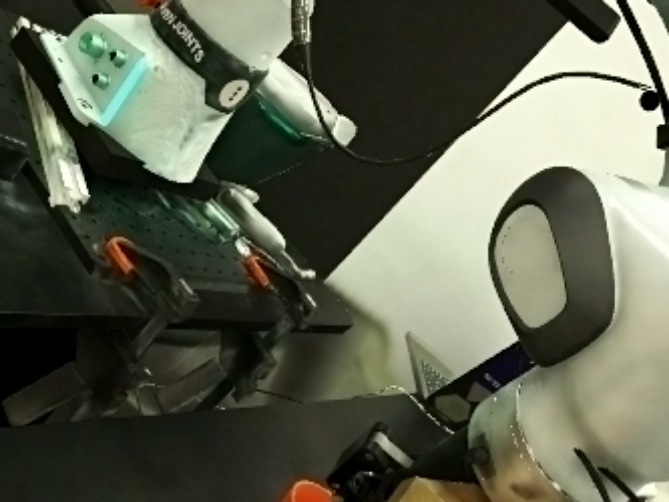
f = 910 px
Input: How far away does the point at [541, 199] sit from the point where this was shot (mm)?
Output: 491 mm.
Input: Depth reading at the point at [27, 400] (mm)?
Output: 845 mm.
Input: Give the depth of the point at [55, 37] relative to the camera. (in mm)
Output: 966 mm.
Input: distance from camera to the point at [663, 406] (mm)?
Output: 432 mm.
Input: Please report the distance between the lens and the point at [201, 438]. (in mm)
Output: 902 mm.
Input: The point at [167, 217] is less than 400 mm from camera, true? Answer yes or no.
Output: No.
